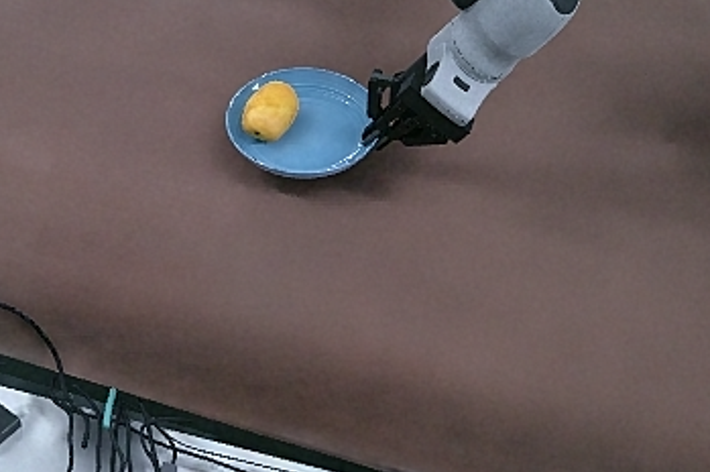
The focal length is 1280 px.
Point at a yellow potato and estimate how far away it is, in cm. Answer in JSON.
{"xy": [263, 112], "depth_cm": 160.9}
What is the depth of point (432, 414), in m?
1.389
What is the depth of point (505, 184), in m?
1.625
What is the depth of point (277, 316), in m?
1.482
